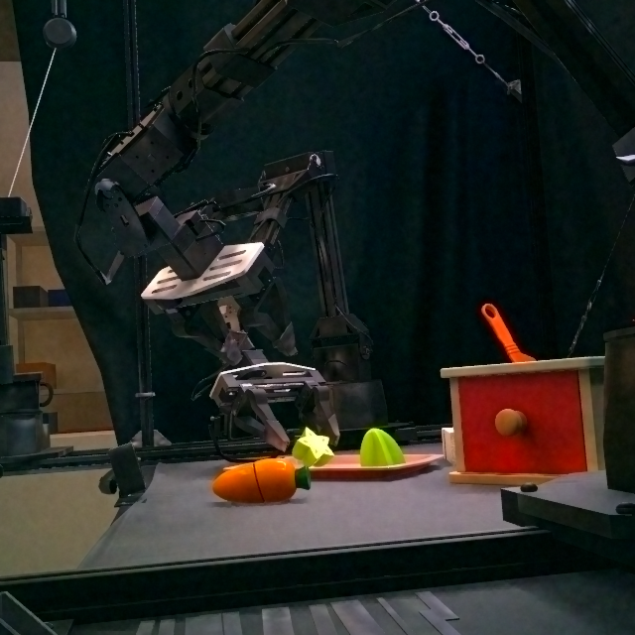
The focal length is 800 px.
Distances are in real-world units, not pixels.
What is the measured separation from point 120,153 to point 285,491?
309 millimetres

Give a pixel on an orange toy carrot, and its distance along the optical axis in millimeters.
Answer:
[284, 480], 672 millimeters

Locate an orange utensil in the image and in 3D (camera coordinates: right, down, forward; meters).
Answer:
(509, 346), at (0.245, 0.037, 1.015)

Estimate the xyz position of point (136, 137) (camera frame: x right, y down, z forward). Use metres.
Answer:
(-0.141, -0.140, 0.620)

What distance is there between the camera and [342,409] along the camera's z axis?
1.222 meters

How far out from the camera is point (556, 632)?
0.953ft

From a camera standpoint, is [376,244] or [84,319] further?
[376,244]

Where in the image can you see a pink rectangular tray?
(331,472)

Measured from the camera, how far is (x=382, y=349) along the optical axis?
57.94 inches

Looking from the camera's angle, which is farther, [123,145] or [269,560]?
[123,145]

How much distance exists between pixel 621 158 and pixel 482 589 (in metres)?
0.210

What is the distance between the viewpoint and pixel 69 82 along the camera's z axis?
143.9 centimetres

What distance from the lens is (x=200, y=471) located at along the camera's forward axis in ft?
3.318

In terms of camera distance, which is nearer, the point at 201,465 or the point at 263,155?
the point at 201,465

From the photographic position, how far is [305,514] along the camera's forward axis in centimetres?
60.2

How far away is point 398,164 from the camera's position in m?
1.498

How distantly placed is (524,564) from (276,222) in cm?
84.3

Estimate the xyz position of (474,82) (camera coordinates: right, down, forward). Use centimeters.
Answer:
(30.2, -45.1, 153.3)

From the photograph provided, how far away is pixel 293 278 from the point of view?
1.532 meters

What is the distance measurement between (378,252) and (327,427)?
0.615m
